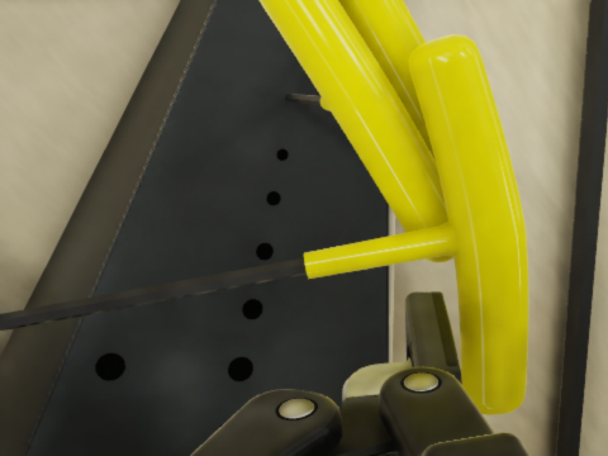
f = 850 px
pixel column 41, row 88 distance to camera (cm) = 24.5
fingertip-to-pixel column 65, row 360 lateral offset (cm) = left by 11.5
forward reach from the gripper tips to pixel column 65, row 360 (cm) = 6.5
pixel column 41, row 88 alignment move from the tool axis (cm) = left by 12.3, up by 3.5
pixel column 65, row 360 vertical offset from gripper line, tool frame (cm) = down by 3.6
